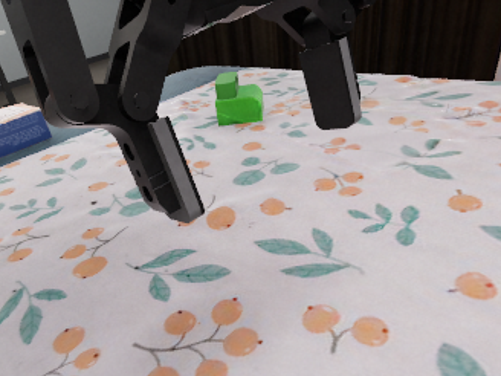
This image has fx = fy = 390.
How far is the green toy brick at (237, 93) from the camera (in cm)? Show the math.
True size ≈ 7.4 cm
Edge pixels: (235, 72), (241, 123)
Size in the image = √((241 - 235)² + (123 - 72)²) = 51 px
Distance from the camera = focal length × true size / size in the image = 390 × 7.4 / 51 = 56.6 cm
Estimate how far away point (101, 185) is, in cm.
46.9
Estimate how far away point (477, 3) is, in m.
0.66
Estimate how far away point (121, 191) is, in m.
0.45
